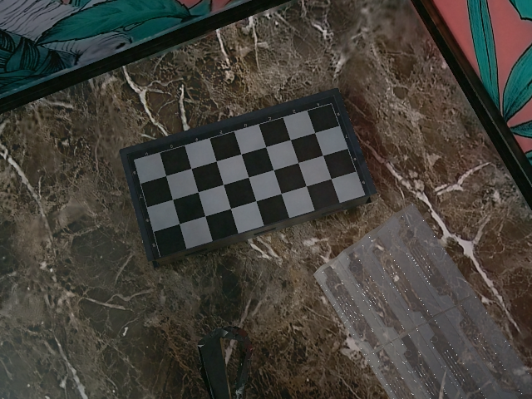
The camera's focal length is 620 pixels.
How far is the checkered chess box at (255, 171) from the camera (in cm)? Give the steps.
Real size ~ 24.6 cm
Edge pixels: (133, 209), (358, 141)
Size in pixels = sqrt((358 - 133)**2 + (209 - 141)**2) = 235 px
Depth = focal length * real size / size in pixels = 620 * 24.6 / 235 = 64.9 cm
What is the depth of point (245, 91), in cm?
71.7
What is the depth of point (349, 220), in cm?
67.6
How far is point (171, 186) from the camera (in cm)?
64.6
